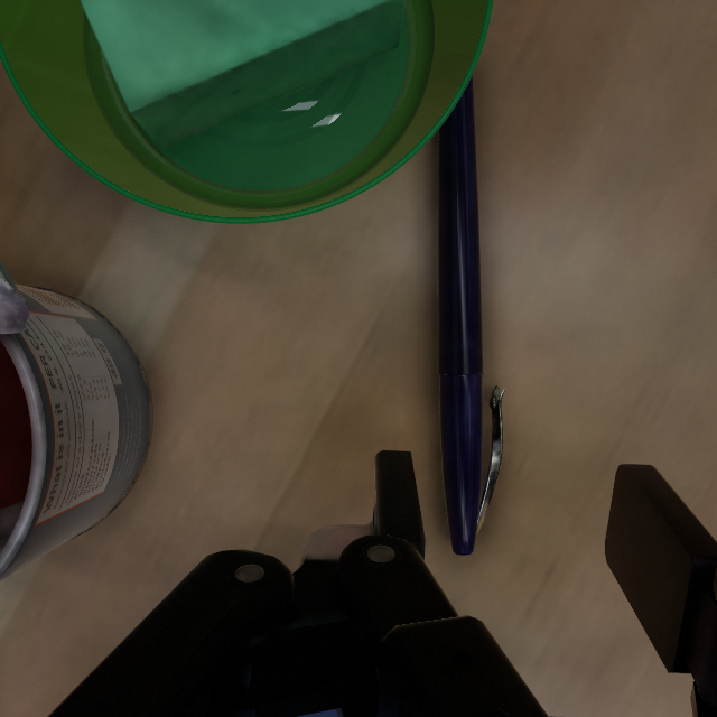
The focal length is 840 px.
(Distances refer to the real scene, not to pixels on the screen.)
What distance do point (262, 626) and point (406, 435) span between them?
13.8 centimetres

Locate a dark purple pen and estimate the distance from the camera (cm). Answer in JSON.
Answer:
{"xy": [464, 223], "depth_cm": 23.1}

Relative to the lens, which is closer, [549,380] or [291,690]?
[291,690]

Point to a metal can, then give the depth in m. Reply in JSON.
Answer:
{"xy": [108, 444], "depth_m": 0.200}

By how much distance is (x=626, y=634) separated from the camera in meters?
0.24

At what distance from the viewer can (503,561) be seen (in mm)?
242

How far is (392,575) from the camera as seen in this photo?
0.375ft

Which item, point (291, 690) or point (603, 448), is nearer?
point (291, 690)

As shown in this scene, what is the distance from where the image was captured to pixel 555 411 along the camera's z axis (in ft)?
0.80

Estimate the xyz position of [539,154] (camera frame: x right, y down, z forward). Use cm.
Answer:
(5.3, -5.9, 24.3)

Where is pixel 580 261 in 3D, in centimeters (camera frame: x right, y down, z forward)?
(6.5, -2.8, 24.3)

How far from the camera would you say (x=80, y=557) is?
0.24 metres

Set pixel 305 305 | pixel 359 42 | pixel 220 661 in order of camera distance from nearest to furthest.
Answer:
pixel 220 661 → pixel 359 42 → pixel 305 305

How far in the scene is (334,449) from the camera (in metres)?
0.24

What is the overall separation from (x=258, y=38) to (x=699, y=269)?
0.14 m

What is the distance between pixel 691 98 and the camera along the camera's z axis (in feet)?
0.80

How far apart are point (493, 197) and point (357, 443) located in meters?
0.08

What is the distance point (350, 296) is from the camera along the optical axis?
0.24 m
